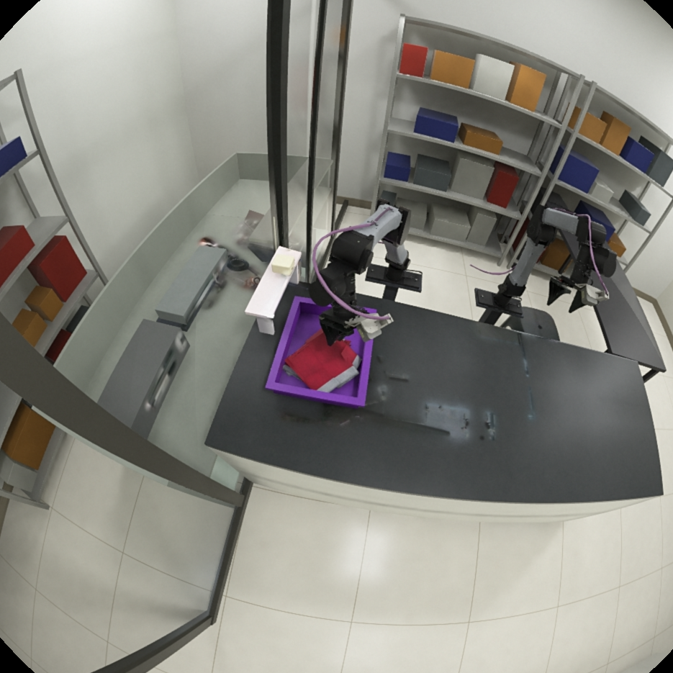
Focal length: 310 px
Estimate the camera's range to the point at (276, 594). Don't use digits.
One hundred nine centimetres
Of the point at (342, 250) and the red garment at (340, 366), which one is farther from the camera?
The red garment at (340, 366)
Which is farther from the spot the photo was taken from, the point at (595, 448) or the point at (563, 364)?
The point at (563, 364)
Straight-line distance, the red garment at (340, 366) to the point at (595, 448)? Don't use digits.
One hundred centimetres
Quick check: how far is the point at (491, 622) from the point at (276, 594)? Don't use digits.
One hundred eleven centimetres
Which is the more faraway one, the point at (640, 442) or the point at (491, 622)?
The point at (491, 622)
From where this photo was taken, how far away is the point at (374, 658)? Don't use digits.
Ninety centimetres
